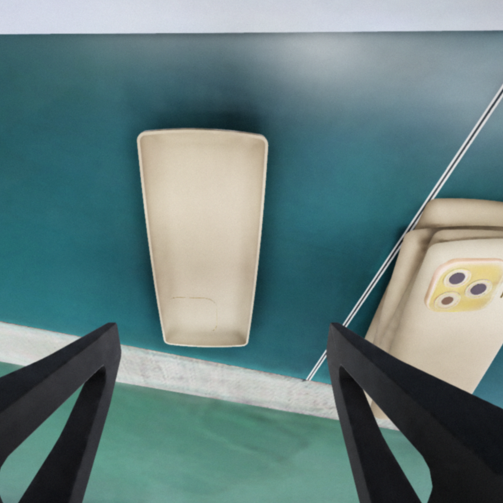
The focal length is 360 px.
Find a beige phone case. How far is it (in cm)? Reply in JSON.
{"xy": [216, 286], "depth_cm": 20.7}
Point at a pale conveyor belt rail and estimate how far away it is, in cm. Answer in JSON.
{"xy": [251, 384], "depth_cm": 26.4}
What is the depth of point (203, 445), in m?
0.325
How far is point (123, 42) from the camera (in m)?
0.138
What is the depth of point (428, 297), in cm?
16.3
